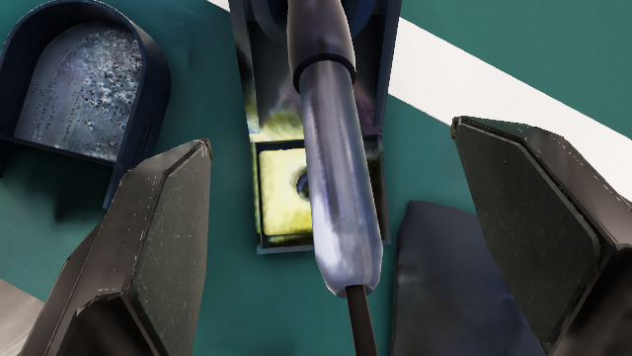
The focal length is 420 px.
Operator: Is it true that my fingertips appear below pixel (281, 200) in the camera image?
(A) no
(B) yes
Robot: A
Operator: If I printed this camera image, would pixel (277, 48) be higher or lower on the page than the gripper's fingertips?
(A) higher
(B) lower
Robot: A
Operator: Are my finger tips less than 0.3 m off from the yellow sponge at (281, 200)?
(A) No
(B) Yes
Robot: B
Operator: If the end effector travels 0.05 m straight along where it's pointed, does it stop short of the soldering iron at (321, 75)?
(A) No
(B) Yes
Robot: A
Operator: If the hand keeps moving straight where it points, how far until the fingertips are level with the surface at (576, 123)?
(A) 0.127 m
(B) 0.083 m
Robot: A
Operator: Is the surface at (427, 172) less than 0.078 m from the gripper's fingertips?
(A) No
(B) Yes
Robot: A
